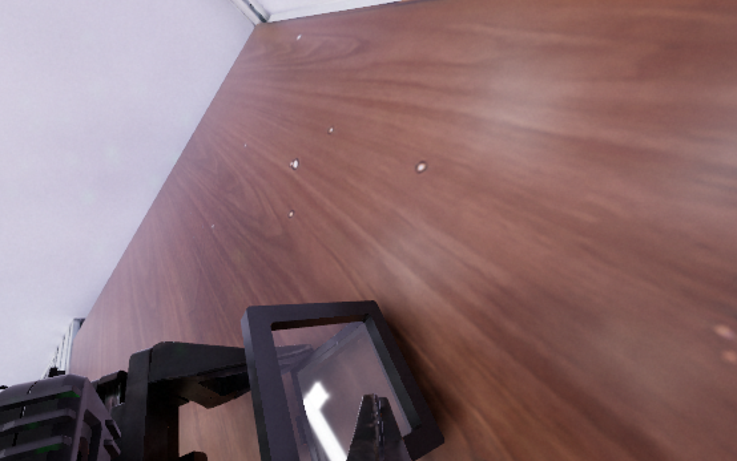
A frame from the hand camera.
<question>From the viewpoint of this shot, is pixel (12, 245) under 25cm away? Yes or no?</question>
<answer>No.</answer>
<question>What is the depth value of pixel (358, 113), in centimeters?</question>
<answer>23.7cm.</answer>
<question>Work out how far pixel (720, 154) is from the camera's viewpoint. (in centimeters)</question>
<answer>10.5cm.</answer>
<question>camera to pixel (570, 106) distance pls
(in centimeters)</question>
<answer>14.2cm.</answer>
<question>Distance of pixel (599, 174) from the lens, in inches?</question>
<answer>4.9in.</answer>
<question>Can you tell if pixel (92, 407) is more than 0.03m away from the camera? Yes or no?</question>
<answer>Yes.</answer>
